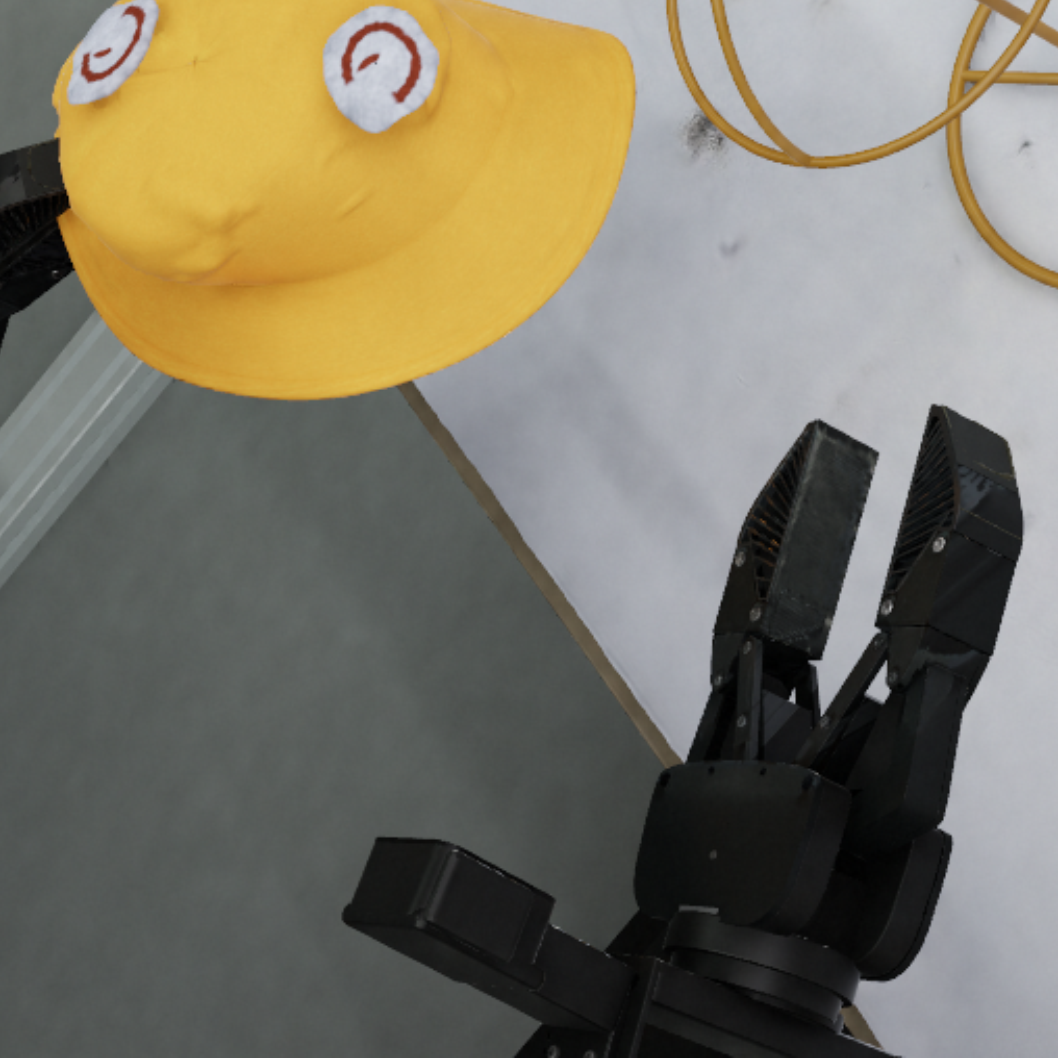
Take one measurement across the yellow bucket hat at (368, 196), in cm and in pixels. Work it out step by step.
True span ~ 19.5 cm
Edges: (60, 73), (569, 276)
Apparent span = sqrt((569 - 60)**2 + (276 - 73)**2) = 548 px
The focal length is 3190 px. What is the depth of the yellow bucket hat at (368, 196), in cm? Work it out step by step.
Distance = focal length * true span / apparent span = 3190 * 19.5 / 548 = 113.5 cm
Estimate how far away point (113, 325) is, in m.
1.20
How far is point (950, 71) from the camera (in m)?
1.23
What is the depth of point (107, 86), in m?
1.13
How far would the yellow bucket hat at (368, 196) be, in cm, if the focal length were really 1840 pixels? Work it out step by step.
Distance = focal length * true span / apparent span = 1840 * 19.5 / 548 = 65.5 cm
